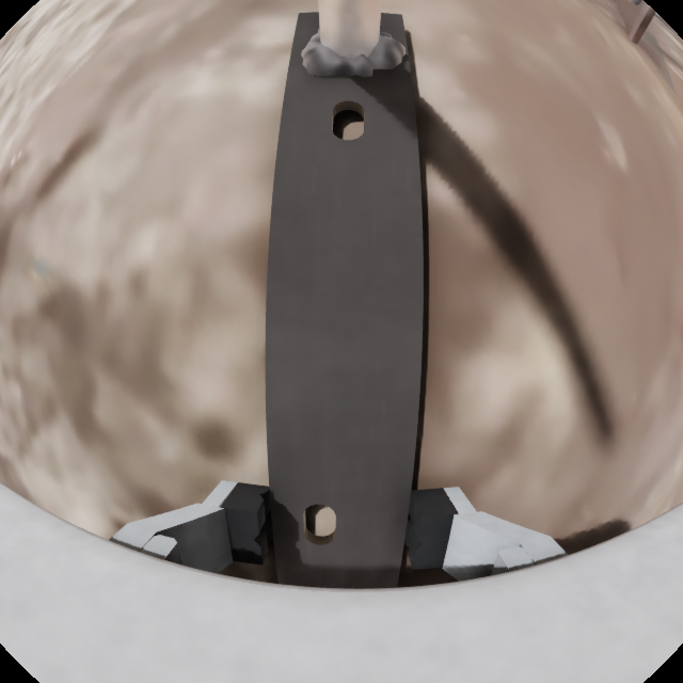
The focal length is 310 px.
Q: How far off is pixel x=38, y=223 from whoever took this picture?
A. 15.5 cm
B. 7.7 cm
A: B
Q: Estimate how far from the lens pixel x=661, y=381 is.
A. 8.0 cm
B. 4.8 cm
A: A
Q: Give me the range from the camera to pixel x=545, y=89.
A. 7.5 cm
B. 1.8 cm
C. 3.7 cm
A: A
